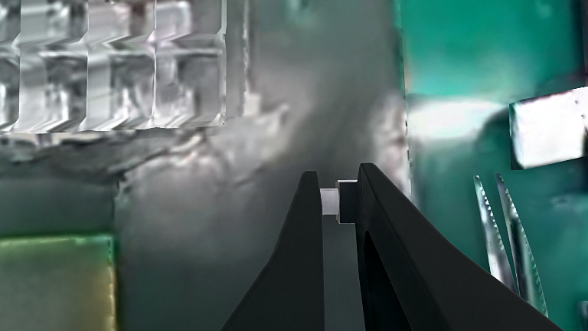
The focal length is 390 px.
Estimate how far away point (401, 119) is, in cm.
11.6
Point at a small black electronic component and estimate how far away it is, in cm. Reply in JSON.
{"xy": [346, 191], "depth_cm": 9.1}
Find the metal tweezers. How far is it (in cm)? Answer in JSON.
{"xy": [527, 289], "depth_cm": 11.1}
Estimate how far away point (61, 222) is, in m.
0.11
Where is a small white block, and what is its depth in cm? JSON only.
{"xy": [536, 123], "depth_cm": 11.1}
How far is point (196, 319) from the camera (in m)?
0.11
